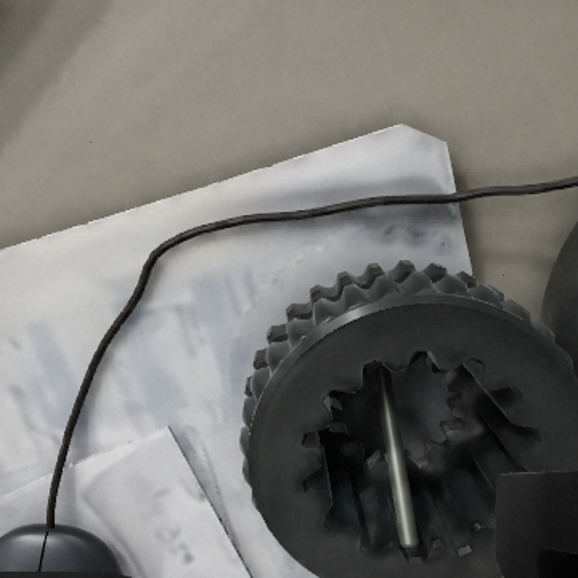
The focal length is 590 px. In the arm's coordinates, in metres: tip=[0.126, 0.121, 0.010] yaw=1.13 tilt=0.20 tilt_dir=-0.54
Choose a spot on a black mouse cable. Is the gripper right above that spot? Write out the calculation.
Black mouse cable: at (492, 191)
Going straight down, the gripper lands at: (252, 335)
Error right in the picture ≈ 0.070 m
Error up in the picture ≈ 0.046 m
Picture right, in the arm's axes = (cos(yaw), sin(yaw)) = (cos(1.13), sin(1.13)) = (0.427, 0.904)
Picture up, in the arm's axes = (-sin(yaw), cos(yaw)) = (-0.904, 0.427)
Move = error right * picture right + error up * picture up = 0.070 * (0.427, 0.904) + 0.046 * (-0.904, 0.427) = (-0.012, 0.083) m
Goal = tip + move = (0.126, 0.121) + (-0.012, 0.083) = (0.114, 0.204) m
Length of the move = sqrt((-0.012)^2 + 0.083^2) = 0.084 m
Lined up (within 0.02 m)? 0.084 >= 0.02, so no
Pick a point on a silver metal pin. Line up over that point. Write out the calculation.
Silver metal pin: at (382, 398)
Going straight down, the gripper lands at: (252, 335)
Error right in the picture ≈ 0.040 m
Error up in the picture ≈ -0.015 m
Picture right, in the arm's axes = (cos(yaw), sin(yaw)) = (cos(1.13), sin(1.13)) = (0.427, 0.904)
Picture up, in the arm's axes = (-sin(yaw), cos(yaw)) = (-0.904, 0.427)
Move = error right * picture right + error up * picture up = 0.040 * (0.427, 0.904) + (-0.015) * (-0.904, 0.427) = (0.031, 0.030) m
Goal = tip + move = (0.126, 0.121) + (0.031, 0.030) = (0.157, 0.151) m
Length of the move = sqrt(0.031^2 + 0.030^2) = 0.043 m
Already lined up (within 0.02 m)? 0.043 >= 0.02, so no
